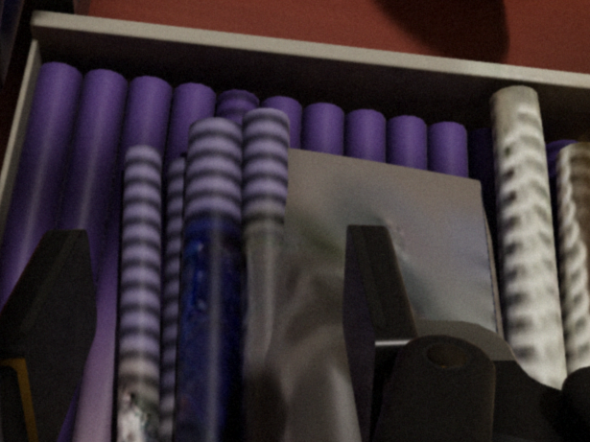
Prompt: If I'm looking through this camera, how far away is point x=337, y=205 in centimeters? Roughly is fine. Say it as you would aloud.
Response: twenty-one centimetres

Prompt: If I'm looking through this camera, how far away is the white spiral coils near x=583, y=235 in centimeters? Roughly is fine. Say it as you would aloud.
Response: twenty-three centimetres

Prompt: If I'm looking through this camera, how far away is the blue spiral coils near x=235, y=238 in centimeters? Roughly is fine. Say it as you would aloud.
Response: twenty centimetres

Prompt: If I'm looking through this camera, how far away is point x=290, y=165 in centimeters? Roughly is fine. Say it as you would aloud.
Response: twenty-two centimetres

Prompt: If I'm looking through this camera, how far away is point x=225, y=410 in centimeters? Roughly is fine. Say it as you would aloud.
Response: eighteen centimetres

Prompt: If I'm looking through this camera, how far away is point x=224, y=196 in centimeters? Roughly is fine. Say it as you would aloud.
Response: twenty-one centimetres

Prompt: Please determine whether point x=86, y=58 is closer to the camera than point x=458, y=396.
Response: no

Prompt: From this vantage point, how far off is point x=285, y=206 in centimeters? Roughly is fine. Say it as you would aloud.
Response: twenty-one centimetres

